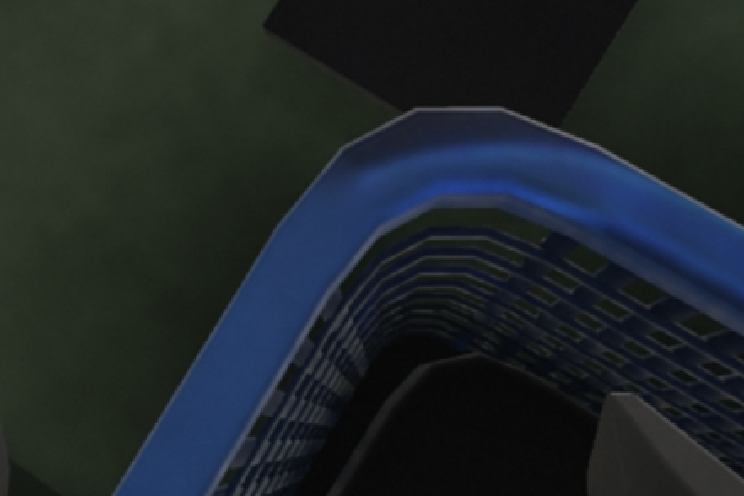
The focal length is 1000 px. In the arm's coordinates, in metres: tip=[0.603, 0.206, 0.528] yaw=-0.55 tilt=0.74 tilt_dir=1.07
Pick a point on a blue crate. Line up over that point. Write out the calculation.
Blue crate: at (420, 177)
Going straight down, the gripper lands at: (341, 389)
Error right in the image ≈ 0.026 m
Error up in the image ≈ 0.065 m
Image right, in the arm's axes = (cos(yaw), sin(yaw)) = (cos(-0.55), sin(-0.55)) = (0.853, -0.523)
Image up, in the arm's axes = (-sin(yaw), cos(yaw)) = (0.523, 0.853)
Move = error right × image right + error up × image up = 0.026 × (0.853, -0.523) + 0.065 × (0.523, 0.853) = (0.056, 0.042) m
Goal = tip + move = (0.603, 0.206) + (0.056, 0.042) = (0.659, 0.248) m
Length of the move = √(0.056² + 0.042²) = 0.070 m
Lined up already (within 0.02 m)? 0.070 ≥ 0.02, so no
